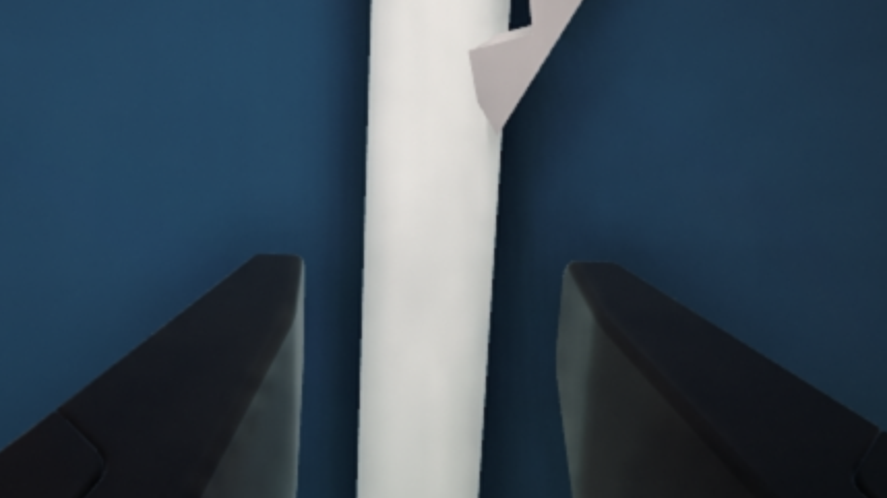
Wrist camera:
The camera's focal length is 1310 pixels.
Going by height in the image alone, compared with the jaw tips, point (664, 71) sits higher.
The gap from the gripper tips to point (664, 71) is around 30mm.
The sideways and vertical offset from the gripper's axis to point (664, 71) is 21mm right and 17mm up.
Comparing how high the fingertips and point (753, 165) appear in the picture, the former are lower.
